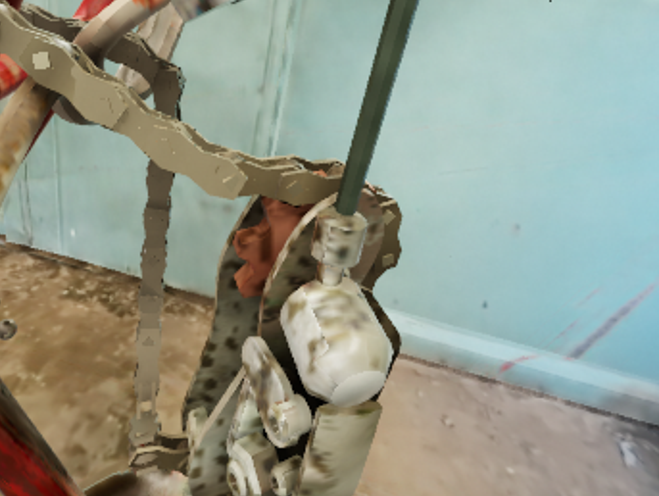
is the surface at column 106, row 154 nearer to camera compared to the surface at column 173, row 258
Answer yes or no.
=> yes
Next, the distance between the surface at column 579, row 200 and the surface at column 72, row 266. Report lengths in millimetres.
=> 568
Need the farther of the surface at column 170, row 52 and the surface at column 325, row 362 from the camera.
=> surface at column 170, row 52
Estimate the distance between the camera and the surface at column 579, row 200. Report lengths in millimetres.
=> 473
